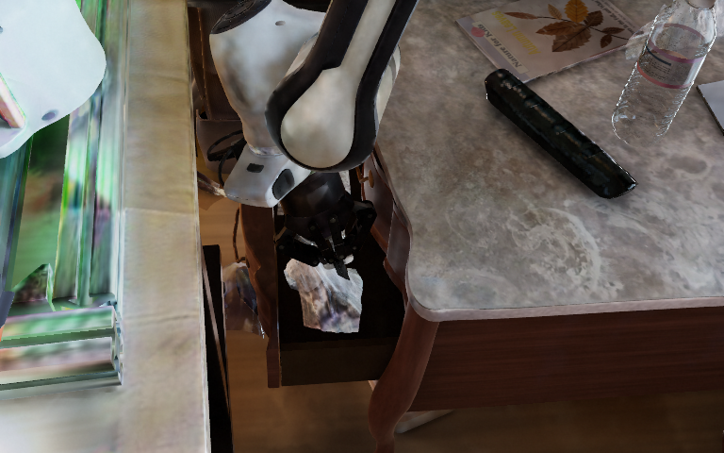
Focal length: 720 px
In camera coordinates, the black remote control near (580, 151) has a depth of 808 millimeters.
From the look of it, the clear plastic water bottle near (678, 33) is 736 millimeters from the camera.
Measured from the camera, the closer of the point at (386, 327) and the point at (317, 403) is the point at (386, 327).
The actual distance between the black remote control near (580, 151) and the clear plastic water bottle near (678, 33) is close to 155 millimeters.
The actual distance between the point at (532, 405) and the point at (193, 94) is close to 867 millimeters.
